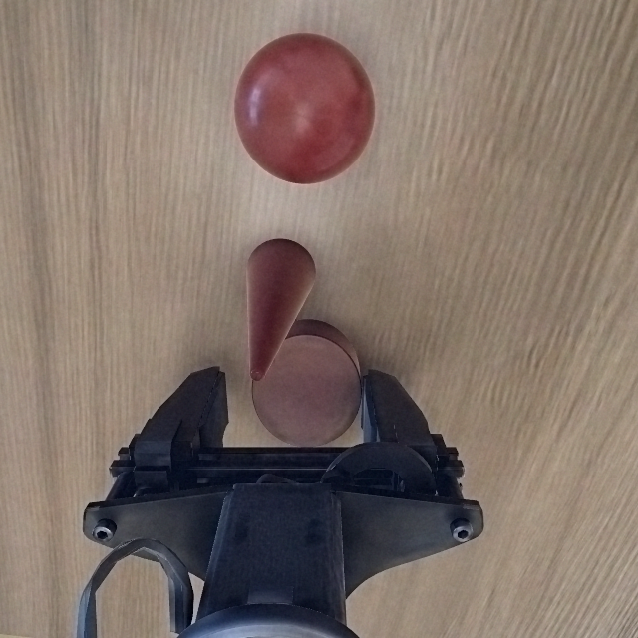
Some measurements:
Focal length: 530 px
<question>Which sits in front relative to the camera, the maroon cone located at (283, 268) or point (64, 574)? Use a full sentence.</question>
<answer>For the maroon cone located at (283, 268) versus point (64, 574), closer to the camera is the maroon cone located at (283, 268).</answer>
<question>What's the z-distance of point (195, 134) from the camera? Use a full sentence.</question>
<answer>In camera coordinates, point (195, 134) has a depth of 17.3 cm.</answer>
<question>Judging from the image, how far is point (64, 574) from point (501, 206)? Use a full sentence.</question>
<answer>Taking depth into account, point (64, 574) and point (501, 206) are 25.3 cm apart.</answer>
<question>How far is point (200, 81) from me, looking through this camera? Use a full sentence.</question>
<answer>Point (200, 81) lies at roughly 16.7 cm from the camera.</answer>
<question>So how far away from us is point (158, 505) in this picture? Use a full sentence.</question>
<answer>In this image, the depth of point (158, 505) is roughly 13.5 cm.</answer>
